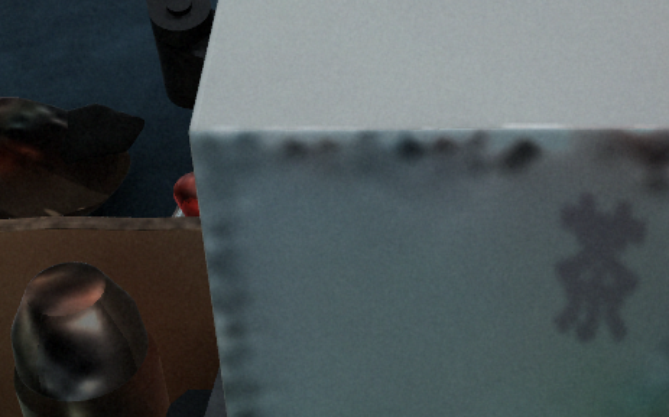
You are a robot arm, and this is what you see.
Is the surface at <22, 318> set back farther from the camera than the surface at <416, 147>? Yes or no?
yes
Could you estimate how far the surface at <506, 397> is from the camera, in metres?
~0.161 m
Which one is closer up, the surface at <62, 295> or the surface at <395, 231>?
the surface at <395, 231>
Please estimate how far the surface at <22, 318> lies from the surface at <379, 130>. (Unit: metres)
~0.160 m
Checking: how far is the surface at <343, 36> from my camera right now, in metres?
~0.150 m
How far from the camera would you say the surface at <379, 130> is, in metres?
~0.137 m
